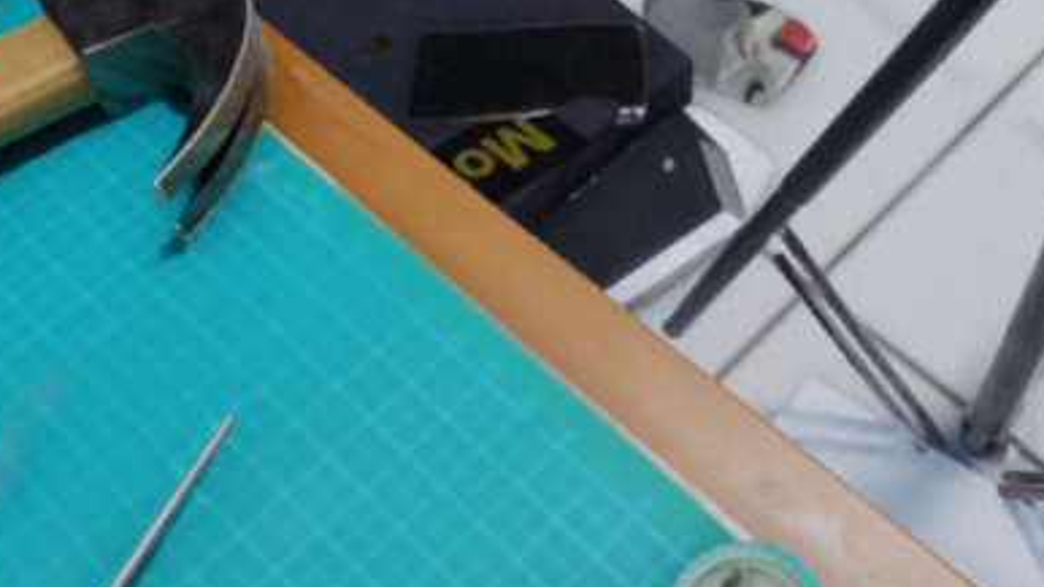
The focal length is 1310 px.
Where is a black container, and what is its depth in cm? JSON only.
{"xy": [642, 201], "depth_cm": 75.8}
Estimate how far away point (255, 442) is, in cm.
24.8
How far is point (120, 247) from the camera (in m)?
0.27
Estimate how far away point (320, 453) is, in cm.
24.7
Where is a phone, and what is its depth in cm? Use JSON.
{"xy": [507, 87], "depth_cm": 76.2}
